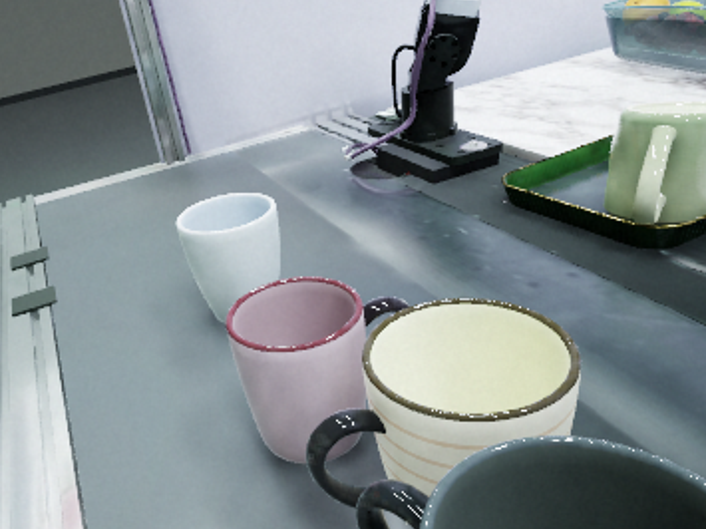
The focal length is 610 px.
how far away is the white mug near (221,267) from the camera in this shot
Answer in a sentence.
The white mug near (221,267) sits about 45.0cm away.

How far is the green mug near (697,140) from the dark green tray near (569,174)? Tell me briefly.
~17.7cm

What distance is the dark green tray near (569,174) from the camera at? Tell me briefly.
About 69.6cm.

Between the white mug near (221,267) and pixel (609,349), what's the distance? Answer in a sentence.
I get 26.7cm.

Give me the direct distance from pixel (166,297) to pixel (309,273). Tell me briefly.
Somewhere around 13.5cm.

